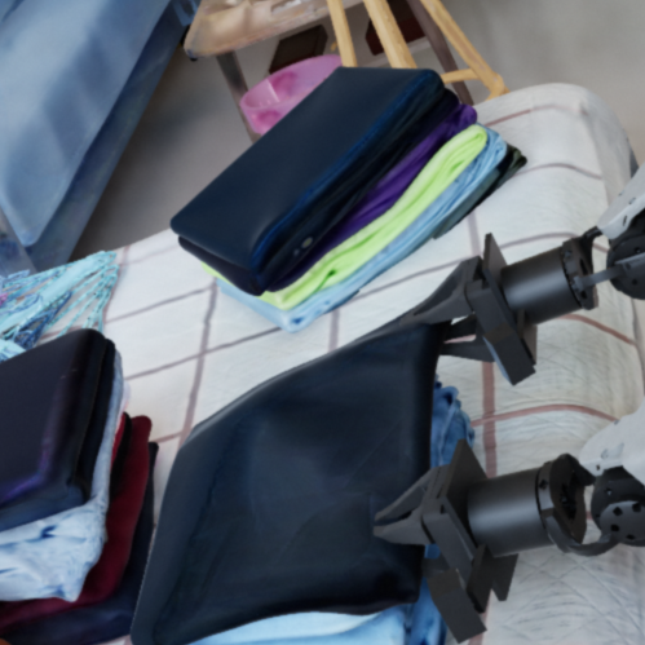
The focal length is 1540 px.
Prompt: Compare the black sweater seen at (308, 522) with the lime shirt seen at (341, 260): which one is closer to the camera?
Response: the black sweater

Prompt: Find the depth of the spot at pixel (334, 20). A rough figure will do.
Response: about 9 feet

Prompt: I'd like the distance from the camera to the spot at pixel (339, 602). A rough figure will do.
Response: about 4 feet

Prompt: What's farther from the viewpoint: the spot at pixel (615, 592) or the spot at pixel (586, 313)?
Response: the spot at pixel (586, 313)

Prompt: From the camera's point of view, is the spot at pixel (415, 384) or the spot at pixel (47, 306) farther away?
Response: the spot at pixel (47, 306)

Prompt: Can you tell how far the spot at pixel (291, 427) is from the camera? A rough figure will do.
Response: about 4 feet

